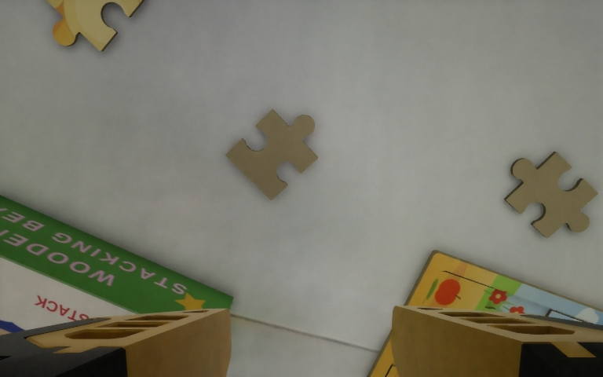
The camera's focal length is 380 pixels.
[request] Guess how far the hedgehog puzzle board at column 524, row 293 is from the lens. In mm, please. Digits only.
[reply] 263
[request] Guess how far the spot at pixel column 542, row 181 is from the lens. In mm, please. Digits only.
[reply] 243
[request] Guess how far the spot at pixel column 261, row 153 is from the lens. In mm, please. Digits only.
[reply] 240
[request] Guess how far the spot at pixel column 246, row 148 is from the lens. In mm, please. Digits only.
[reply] 239
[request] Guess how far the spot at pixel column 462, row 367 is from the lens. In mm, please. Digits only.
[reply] 67
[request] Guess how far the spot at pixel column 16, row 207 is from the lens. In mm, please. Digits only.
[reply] 247
